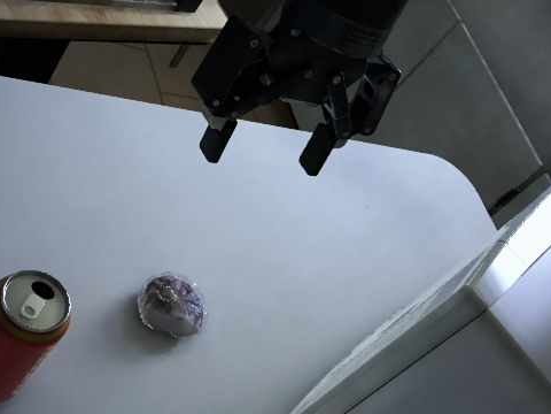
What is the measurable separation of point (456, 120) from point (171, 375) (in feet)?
4.25

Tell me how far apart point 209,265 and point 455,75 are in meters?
1.20

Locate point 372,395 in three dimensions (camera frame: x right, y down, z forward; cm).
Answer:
(8.3, 16.1, 71.4)

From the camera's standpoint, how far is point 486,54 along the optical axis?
6.270ft

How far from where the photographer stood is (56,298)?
2.146ft

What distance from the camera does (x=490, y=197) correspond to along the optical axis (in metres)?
1.84

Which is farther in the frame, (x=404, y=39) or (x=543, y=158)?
(x=404, y=39)

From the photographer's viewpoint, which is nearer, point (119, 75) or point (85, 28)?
point (85, 28)

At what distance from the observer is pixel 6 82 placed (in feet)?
3.06

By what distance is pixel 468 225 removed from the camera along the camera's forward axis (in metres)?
1.30

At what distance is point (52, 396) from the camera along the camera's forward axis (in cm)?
73.5

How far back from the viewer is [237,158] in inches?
42.58

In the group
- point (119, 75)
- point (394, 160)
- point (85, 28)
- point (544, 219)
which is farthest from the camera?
point (119, 75)

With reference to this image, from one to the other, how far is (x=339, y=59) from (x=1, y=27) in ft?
1.88

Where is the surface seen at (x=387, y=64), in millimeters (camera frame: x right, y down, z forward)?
(81, -103, 607)

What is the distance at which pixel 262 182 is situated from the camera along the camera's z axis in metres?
1.08

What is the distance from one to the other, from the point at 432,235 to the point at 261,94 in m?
0.72
